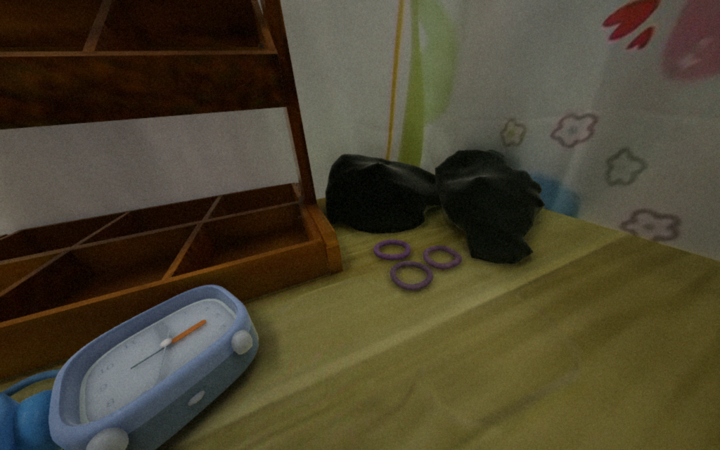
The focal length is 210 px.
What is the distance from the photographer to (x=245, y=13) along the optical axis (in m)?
0.249

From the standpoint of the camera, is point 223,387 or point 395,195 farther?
point 395,195

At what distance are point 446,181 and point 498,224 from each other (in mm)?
134

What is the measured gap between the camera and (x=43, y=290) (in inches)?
8.05

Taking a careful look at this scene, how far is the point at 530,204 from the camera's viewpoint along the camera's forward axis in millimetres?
257

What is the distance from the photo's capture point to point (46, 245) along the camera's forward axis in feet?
1.069

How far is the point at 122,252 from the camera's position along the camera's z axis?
0.843ft

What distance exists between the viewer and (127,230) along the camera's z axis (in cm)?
33.0

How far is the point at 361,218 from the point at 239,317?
0.197 metres

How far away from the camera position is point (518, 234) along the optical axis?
9.26 inches

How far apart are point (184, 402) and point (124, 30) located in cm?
32.3

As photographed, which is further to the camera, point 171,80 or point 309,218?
point 309,218

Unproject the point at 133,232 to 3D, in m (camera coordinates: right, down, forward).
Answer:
(-0.363, 0.012, 0.342)

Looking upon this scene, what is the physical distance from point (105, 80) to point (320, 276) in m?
0.239

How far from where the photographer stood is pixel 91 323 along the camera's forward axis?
0.541 feet

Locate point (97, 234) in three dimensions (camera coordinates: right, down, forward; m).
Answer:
(-0.342, 0.012, 0.277)

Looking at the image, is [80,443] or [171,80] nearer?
[80,443]
